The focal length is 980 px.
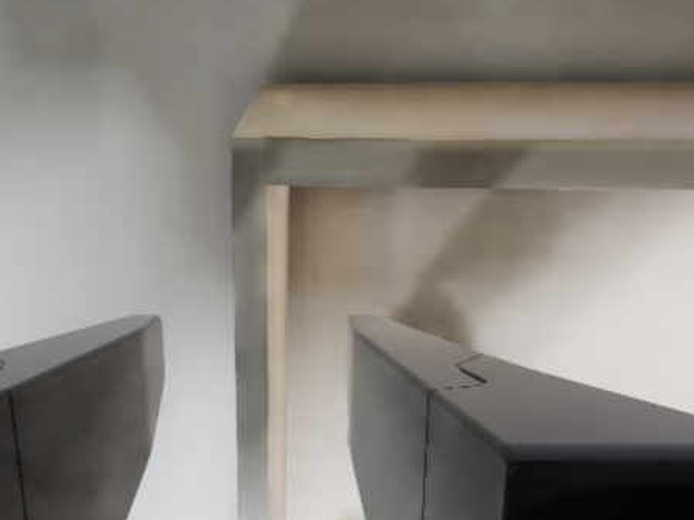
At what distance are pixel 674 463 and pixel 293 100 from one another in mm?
98

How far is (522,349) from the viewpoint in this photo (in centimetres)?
17.8

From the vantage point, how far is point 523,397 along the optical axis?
81 mm

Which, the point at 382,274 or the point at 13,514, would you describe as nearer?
the point at 13,514

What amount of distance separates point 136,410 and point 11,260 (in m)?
0.064

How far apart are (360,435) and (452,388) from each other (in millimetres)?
37

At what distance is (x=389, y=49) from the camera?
0.518ft

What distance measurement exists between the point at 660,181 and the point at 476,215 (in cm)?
3.7

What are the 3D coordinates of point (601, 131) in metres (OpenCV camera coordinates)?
(0.036, -0.018, 0.139)

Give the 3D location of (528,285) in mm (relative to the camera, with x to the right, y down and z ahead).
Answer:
(32, 4, 173)

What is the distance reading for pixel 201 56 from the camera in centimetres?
15.8

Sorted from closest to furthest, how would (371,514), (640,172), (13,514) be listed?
(13,514), (371,514), (640,172)

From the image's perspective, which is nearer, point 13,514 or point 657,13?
point 13,514

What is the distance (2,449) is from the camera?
8.2cm

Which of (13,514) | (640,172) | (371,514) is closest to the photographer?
(13,514)

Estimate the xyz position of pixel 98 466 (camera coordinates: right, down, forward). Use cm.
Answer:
(-2.7, 2.2, 10.7)

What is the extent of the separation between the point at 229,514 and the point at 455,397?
0.124 meters

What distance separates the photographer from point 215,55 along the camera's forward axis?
0.157 m

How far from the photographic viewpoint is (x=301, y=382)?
7.10 inches

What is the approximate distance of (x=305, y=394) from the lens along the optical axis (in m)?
0.181

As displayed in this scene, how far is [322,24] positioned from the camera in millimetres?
156

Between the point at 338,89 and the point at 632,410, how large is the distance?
0.090 meters
